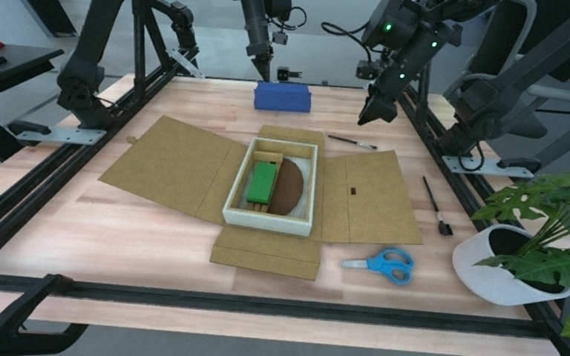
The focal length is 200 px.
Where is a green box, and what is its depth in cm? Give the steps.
Pixel: (261, 188)
Endpoints: (251, 180), (273, 186)
Size in the image = √((273 − 251)² + (186 − 180)²) = 23 px
Physical size ≈ 4.5 cm
Distance = focal length × physical size / size in the image = 200 × 4.5 / 23 = 39.1 cm
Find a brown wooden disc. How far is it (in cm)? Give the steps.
Pixel: (293, 175)
Endpoints: (274, 185), (302, 193)
Size in the image = √((302 − 274)² + (193 − 185)²) = 29 px
Physical size ≈ 6.2 cm
Distance = focal length × physical size / size in the image = 200 × 6.2 / 29 = 42.8 cm
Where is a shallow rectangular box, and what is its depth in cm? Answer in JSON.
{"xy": [295, 153], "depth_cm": 47.9}
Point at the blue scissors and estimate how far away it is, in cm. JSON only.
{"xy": [381, 262], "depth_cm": 32.7}
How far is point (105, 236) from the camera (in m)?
0.348
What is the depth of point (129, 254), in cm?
32.9
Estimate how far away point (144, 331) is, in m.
0.912
